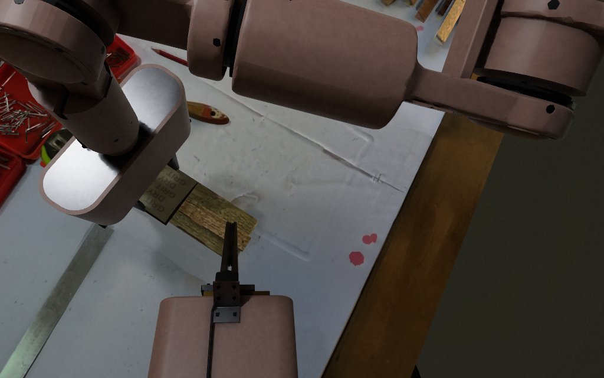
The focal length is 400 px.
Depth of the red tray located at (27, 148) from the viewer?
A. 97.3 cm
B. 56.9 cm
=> B
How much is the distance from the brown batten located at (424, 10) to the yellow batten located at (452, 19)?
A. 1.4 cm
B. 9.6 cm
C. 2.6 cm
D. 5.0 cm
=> D
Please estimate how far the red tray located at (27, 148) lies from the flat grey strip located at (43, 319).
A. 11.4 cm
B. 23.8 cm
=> B
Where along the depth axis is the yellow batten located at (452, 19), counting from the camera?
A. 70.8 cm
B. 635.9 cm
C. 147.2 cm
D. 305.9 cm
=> A
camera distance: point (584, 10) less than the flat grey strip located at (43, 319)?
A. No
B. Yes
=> B
